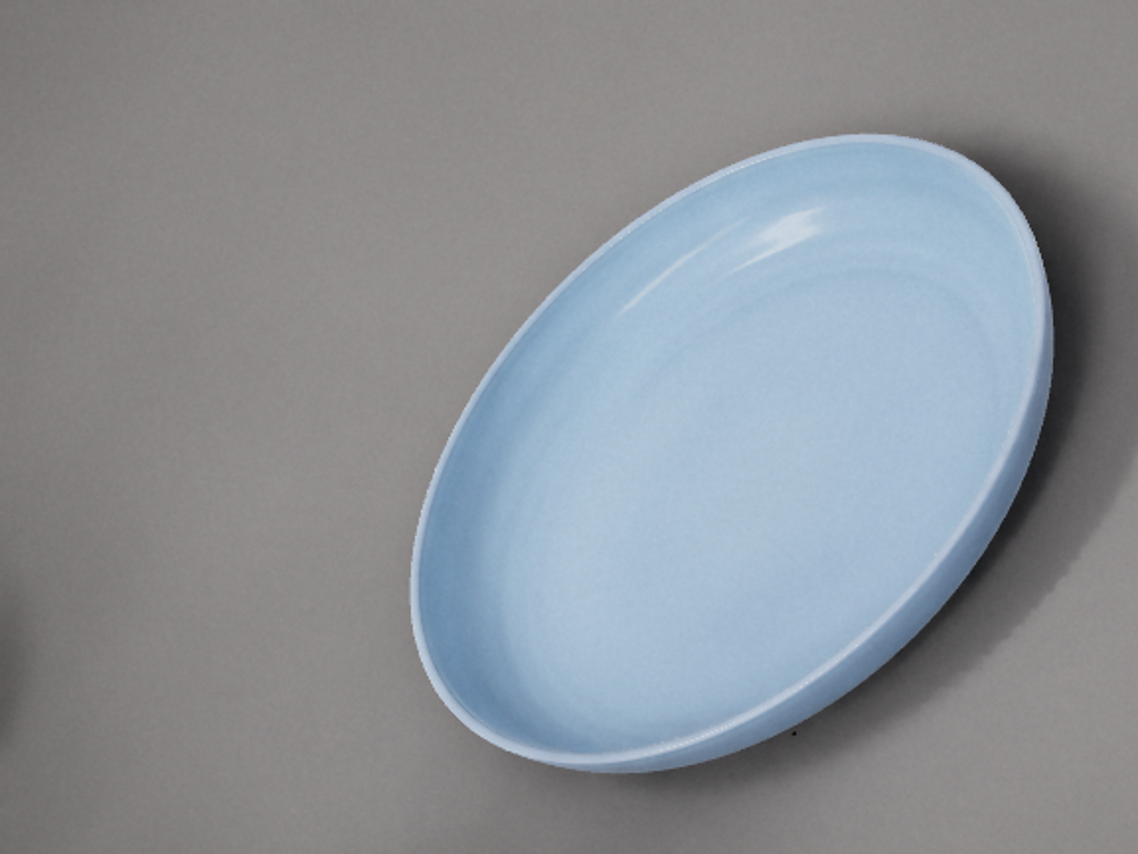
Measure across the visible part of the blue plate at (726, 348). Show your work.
Physical size ~ 19.7 cm
Opposite edges: (470, 727), (1005, 192)
Size in pixels = sqrt((1005 - 470)**2 + (727 - 192)**2) = 757 px
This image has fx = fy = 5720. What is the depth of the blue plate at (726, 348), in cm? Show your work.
Distance from the camera = focal length * physical size / size in pixels = 5720 * 19.7 / 757 = 148.9 cm
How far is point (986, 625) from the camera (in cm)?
142.8
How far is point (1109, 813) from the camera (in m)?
1.365
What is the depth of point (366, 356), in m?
1.643
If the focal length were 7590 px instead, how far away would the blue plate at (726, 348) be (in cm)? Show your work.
Distance from the camera = focal length * physical size / size in pixels = 7590 * 19.7 / 757 = 197.5 cm
